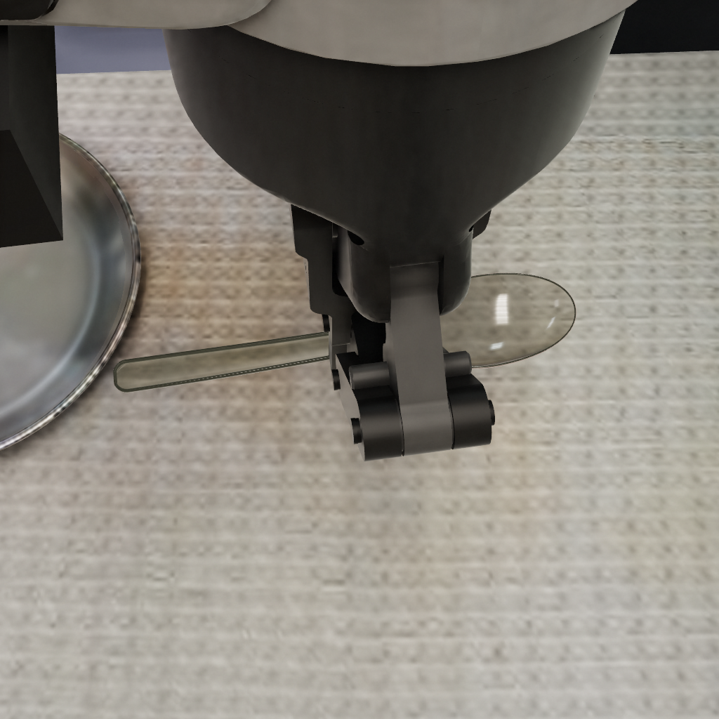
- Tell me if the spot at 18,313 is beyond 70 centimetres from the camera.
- no
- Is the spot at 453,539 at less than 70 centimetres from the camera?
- yes
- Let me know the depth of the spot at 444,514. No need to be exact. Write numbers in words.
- thirty-three centimetres
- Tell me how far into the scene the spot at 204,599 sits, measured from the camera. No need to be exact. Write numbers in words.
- thirty-two centimetres
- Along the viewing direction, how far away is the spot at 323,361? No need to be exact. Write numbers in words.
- thirty-six centimetres
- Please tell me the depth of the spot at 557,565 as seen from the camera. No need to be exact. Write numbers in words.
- thirty-three centimetres
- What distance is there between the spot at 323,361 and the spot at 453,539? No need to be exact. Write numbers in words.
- eight centimetres
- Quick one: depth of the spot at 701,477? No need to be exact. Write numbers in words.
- thirty-four centimetres
